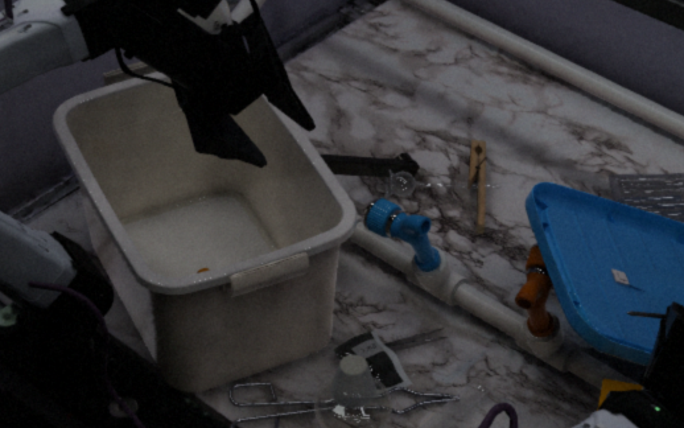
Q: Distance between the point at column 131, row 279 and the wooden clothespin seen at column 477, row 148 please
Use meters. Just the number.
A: 0.50
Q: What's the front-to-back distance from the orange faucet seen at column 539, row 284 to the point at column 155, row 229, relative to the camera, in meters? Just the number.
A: 0.26
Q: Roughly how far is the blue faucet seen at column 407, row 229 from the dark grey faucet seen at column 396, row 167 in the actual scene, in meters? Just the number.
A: 0.24
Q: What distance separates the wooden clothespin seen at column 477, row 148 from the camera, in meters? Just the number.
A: 2.05
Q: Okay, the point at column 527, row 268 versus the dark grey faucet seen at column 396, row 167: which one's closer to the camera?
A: point at column 527, row 268
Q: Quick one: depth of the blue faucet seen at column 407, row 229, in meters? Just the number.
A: 1.76
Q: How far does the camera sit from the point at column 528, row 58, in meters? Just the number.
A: 2.18
